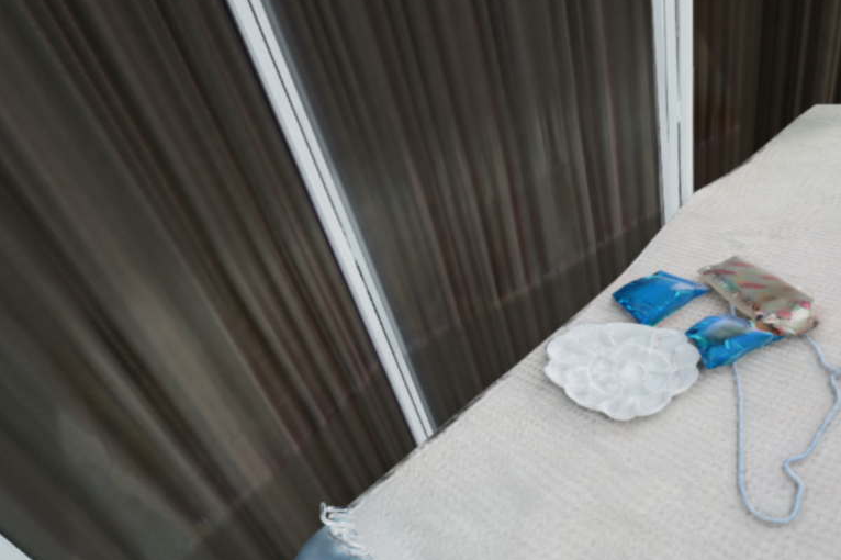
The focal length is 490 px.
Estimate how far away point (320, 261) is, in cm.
82.8
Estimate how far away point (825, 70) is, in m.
1.313
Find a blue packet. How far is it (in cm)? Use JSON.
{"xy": [730, 343], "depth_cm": 56.7}
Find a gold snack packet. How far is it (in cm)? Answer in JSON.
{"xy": [783, 311], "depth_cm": 57.5}
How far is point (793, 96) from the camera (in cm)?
134.9
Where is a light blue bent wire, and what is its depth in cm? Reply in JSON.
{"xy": [800, 489], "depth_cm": 42.8}
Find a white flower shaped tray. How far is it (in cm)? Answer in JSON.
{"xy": [666, 367], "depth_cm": 58.4}
